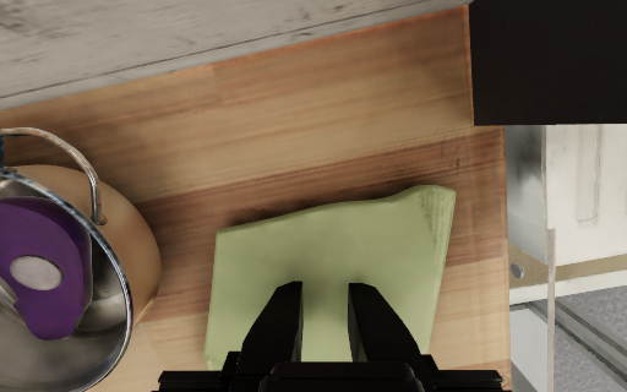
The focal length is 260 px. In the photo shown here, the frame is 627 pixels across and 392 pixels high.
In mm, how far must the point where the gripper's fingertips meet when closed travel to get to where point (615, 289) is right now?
1008

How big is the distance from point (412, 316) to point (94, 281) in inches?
5.74

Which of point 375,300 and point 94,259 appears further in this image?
point 94,259

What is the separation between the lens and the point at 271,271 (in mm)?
111

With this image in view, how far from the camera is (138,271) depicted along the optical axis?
4.04 inches

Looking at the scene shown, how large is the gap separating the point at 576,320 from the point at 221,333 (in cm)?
57.7

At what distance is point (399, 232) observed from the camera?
106 mm

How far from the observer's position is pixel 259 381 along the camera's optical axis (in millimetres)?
67

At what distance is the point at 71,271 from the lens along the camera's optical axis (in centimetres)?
10.4

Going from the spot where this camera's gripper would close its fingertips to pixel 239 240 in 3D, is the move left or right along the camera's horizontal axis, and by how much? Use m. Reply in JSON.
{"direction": "left", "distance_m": 0.035}

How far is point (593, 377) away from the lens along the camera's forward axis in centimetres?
77.5

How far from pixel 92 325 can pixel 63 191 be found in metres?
0.08

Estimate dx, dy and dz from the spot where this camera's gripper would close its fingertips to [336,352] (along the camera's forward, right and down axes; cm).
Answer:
(0.3, 0.5, 2.6)

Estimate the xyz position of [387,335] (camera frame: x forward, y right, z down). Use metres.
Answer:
(0.081, 0.023, 0.043)

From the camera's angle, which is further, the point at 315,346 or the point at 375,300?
the point at 315,346

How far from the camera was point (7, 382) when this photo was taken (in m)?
0.11

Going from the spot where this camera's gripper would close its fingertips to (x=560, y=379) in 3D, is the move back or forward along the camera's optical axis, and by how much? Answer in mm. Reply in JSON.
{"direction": "forward", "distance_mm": 658}

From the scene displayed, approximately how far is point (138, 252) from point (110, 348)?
0.158 feet

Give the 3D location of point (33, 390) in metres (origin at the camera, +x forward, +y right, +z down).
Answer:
(0.106, -0.112, 0.078)

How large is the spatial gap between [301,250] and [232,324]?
1.87 inches

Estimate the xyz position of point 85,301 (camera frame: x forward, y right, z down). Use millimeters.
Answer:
(112, -97, 45)

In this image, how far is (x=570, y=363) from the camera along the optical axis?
2.498 ft

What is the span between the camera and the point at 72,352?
12.0cm

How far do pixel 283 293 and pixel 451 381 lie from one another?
6.0cm
